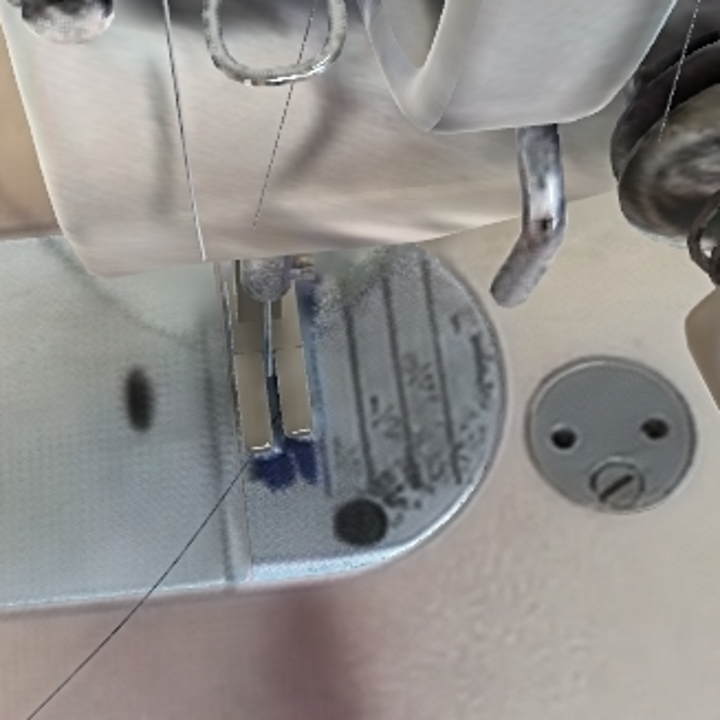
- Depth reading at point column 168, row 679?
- Around 9.4 inches.
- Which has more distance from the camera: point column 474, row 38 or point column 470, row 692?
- Point column 470, row 692.
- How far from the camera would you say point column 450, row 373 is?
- The camera is 10.3 inches from point column 450, row 373.
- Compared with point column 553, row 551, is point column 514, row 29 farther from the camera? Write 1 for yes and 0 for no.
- 0
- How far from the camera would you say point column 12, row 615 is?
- 9.5 inches or so.
